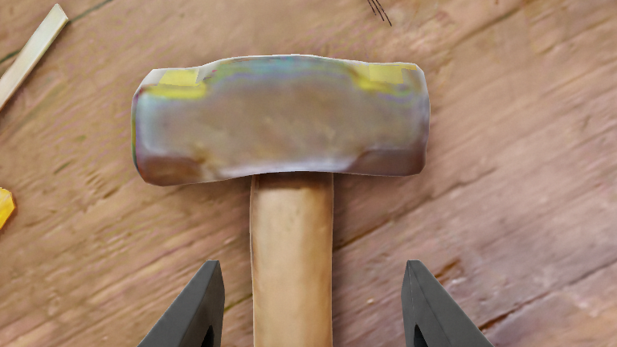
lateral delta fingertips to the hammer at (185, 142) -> Left: 41 mm
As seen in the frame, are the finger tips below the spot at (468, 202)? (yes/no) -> Yes
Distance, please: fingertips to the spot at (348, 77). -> Approx. 65 mm
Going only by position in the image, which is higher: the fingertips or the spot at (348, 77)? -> The spot at (348, 77)
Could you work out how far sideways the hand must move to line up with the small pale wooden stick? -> Left: 106 mm
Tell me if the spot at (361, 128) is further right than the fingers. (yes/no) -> Yes
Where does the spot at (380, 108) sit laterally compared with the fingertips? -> Right: 22 mm
